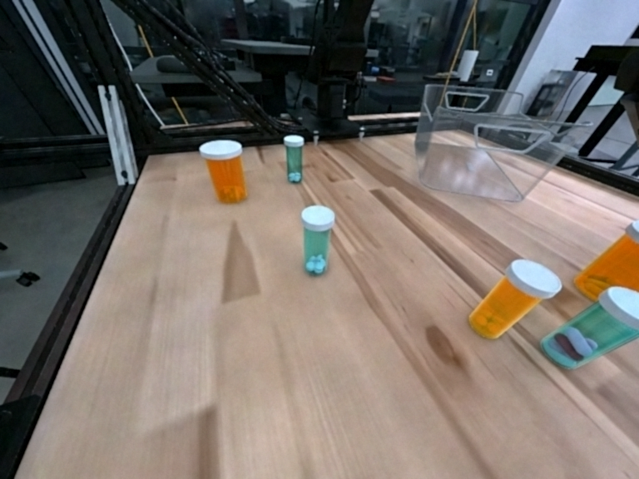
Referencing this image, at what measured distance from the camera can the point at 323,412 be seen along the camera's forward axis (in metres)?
0.136

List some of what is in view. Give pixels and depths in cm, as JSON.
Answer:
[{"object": "large orange medicine bottle", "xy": [224, 178], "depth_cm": 27.4}, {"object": "clear plastic bin", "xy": [449, 149], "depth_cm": 30.2}, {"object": "teal medicine bottle", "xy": [320, 248], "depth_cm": 19.0}, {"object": "small orange medicine bottle", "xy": [505, 312], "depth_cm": 15.4}]

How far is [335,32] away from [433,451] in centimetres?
51.1

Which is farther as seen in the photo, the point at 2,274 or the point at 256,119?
the point at 2,274

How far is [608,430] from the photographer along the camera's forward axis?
0.136 metres

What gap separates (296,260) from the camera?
8.98 inches

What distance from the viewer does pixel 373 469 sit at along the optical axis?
0.391 feet

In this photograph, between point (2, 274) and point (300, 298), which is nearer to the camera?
point (300, 298)

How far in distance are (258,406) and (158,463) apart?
52 mm

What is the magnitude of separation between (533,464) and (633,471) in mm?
53

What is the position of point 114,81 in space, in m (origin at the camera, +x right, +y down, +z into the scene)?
(-0.295, -0.227, 0.330)

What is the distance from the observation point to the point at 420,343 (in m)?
0.171

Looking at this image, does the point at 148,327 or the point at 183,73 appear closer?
the point at 148,327

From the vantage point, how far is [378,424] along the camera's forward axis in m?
0.133

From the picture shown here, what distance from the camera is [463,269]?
229 mm

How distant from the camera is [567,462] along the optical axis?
0.124 m

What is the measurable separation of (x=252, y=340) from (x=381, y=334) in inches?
3.78

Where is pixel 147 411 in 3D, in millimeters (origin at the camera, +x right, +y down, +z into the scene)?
(-100, 100, 133)
